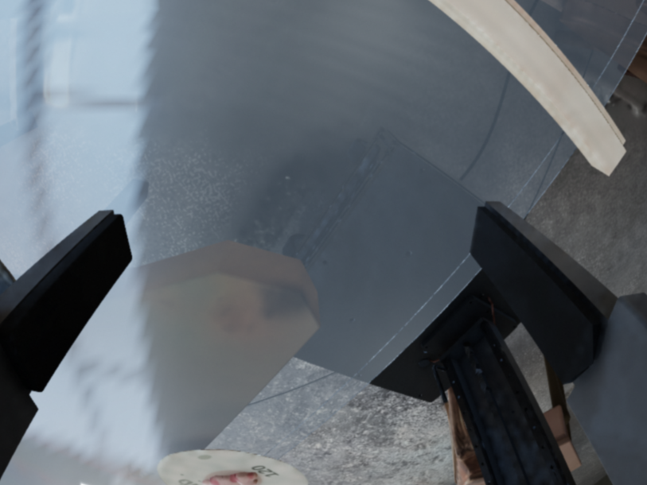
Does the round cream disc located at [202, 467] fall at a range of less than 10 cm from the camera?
Nope
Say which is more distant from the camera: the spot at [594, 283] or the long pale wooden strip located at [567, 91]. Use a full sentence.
Between the spot at [594, 283] and the long pale wooden strip located at [567, 91], the more distant from the lens is the long pale wooden strip located at [567, 91].
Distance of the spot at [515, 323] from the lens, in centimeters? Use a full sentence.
The distance from the camera to the spot at [515, 323] is 81.4 cm.
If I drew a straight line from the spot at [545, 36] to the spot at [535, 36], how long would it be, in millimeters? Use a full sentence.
As the crow flies, the spot at [545, 36] to the spot at [535, 36] is 7 mm.
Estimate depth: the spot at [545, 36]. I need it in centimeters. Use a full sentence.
Relative to the camera, the spot at [545, 36] sits at a depth of 8.2 cm.
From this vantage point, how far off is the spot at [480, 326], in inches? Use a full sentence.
The distance between the lens and the spot at [480, 326] is 29.4 in.
